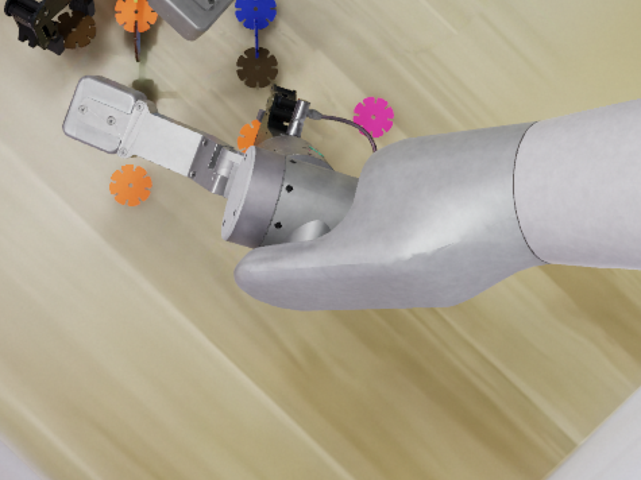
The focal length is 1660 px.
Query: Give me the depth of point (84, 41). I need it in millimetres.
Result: 1231 mm
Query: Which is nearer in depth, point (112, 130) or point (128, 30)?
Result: point (112, 130)
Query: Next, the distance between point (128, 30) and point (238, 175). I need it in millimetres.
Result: 335 mm
